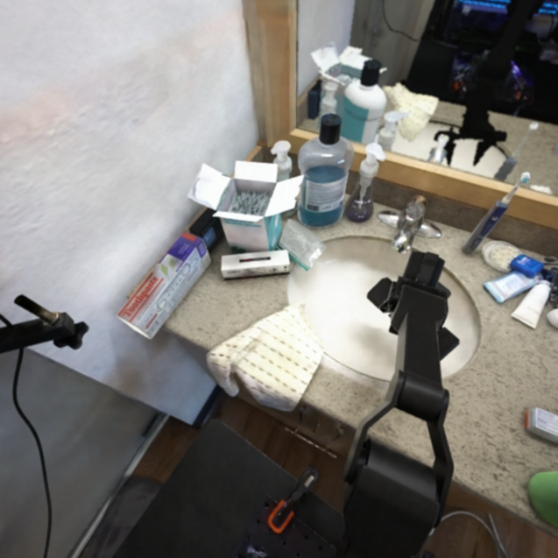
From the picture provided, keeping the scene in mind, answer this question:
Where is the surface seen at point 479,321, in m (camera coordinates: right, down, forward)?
(0.424, 0.091, 0.652)

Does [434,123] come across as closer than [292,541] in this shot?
No

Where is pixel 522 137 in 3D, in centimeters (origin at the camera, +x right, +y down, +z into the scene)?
(45.8, -26.5, 57.9)

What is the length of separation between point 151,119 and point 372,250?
60.7cm

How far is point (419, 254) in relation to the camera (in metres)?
0.522

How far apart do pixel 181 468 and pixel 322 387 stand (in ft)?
0.973

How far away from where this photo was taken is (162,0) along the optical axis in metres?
0.465

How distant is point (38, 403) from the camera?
731 millimetres

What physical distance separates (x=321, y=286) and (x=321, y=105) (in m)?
0.443

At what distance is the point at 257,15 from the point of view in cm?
61.3

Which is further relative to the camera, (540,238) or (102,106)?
(540,238)

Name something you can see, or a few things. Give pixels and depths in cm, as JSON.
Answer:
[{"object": "cream patterned towel", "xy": [279, 356], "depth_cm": 60.3}, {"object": "toothpaste box", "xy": [163, 293], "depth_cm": 60.5}, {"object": "light blue tube", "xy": [521, 281], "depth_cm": 66.9}, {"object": "blue mouthwash bottle", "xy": [327, 194], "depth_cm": 70.5}, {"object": "small white box", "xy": [249, 267], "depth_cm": 68.9}]

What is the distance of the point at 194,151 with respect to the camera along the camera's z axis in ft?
2.151

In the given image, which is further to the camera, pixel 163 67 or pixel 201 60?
pixel 201 60

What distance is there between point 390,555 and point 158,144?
65.3cm

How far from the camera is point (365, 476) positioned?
271 mm

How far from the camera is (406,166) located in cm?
71.5

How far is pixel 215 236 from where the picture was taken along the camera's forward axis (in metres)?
0.761
